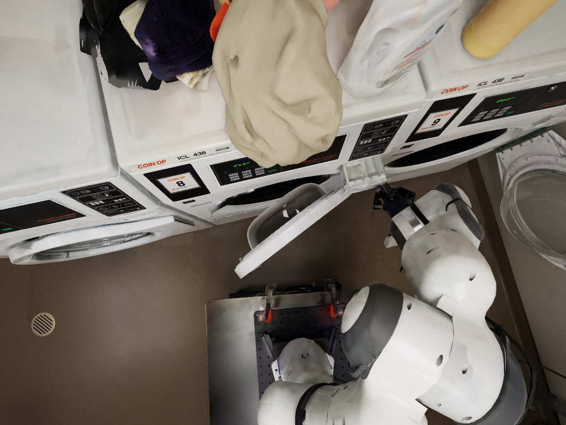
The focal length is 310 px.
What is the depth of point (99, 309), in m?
1.700
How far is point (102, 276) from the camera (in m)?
1.719
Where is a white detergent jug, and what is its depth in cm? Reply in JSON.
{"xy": [376, 44], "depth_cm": 53.9}
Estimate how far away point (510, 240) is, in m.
1.665
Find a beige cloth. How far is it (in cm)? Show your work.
Pixel: (303, 116)
Edge pixels: (221, 89), (332, 70)
Size in the image = √((332 - 221)² + (89 - 70)²) = 113 px
Physical size ≈ 20.3 cm
Depth = focal length · physical size / size in the image = 310 · 20.3 / 113 = 55.7 cm
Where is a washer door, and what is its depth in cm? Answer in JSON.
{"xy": [305, 212], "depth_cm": 97.4}
